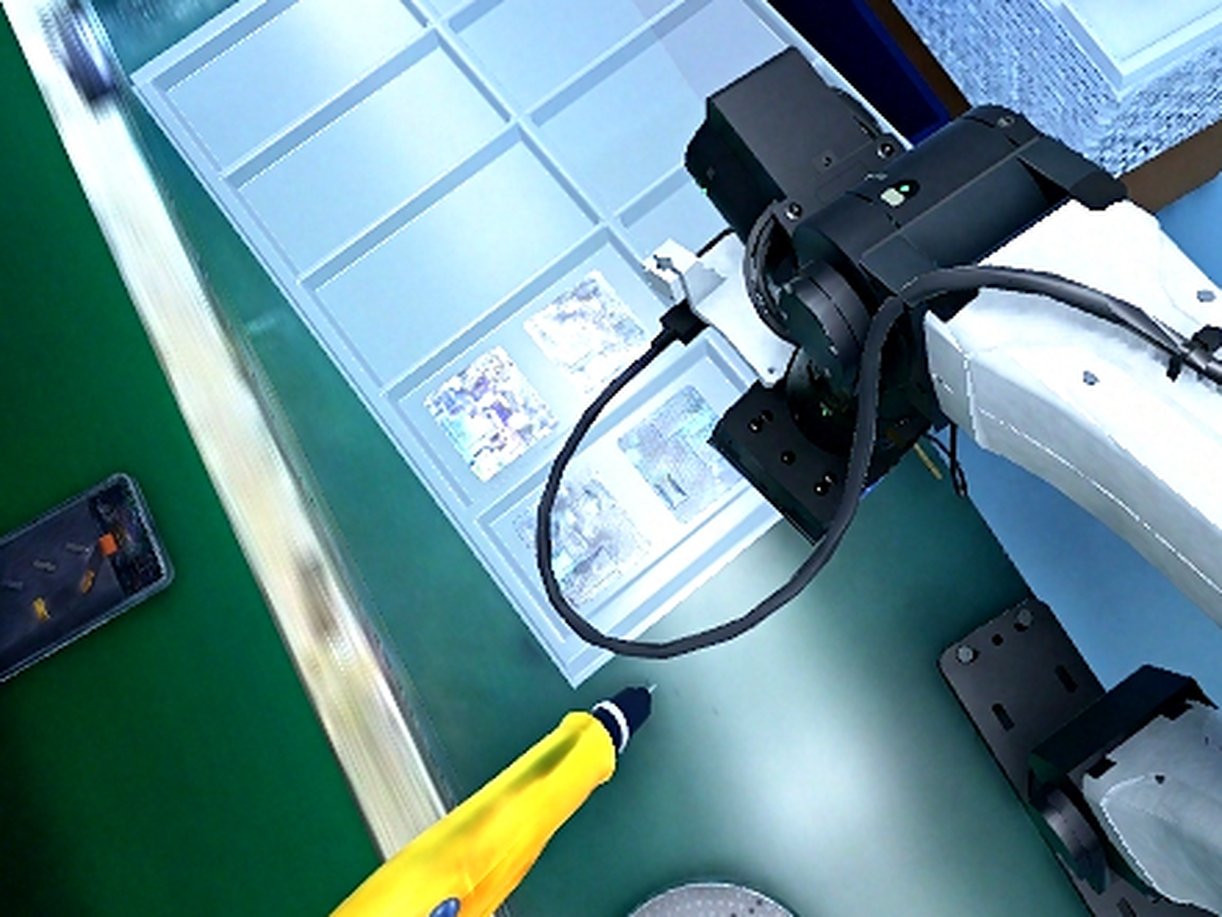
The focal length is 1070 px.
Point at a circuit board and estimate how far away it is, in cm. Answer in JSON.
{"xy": [591, 353], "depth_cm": 65.6}
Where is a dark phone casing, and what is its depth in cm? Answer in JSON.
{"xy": [106, 547], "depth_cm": 64.6}
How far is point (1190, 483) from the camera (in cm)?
22.3
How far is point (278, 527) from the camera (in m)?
0.640
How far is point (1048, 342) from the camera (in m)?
0.250
